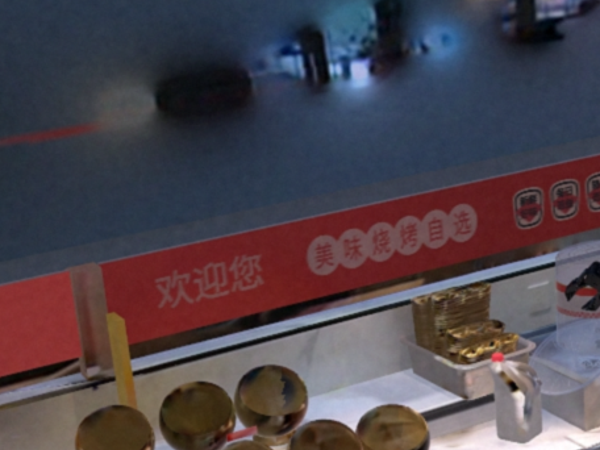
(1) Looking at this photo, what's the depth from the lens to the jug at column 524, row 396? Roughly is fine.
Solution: Roughly 3.9 meters from the viewpoint.
